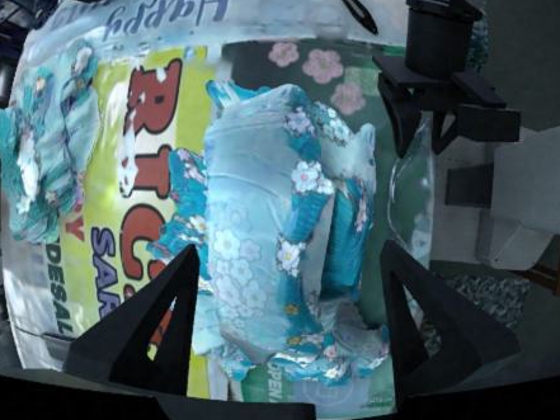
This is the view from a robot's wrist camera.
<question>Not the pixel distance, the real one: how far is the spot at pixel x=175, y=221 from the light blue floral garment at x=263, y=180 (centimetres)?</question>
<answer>12.5 cm</answer>
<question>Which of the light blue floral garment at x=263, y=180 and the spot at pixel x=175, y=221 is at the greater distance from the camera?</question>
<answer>the spot at pixel x=175, y=221</answer>
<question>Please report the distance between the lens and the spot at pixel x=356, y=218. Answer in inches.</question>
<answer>7.7 in</answer>
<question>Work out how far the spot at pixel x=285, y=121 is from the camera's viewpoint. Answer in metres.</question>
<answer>0.206 m</answer>
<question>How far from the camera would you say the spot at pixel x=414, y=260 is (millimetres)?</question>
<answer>103 mm</answer>
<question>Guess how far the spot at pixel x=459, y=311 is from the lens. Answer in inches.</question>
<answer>2.8 in</answer>
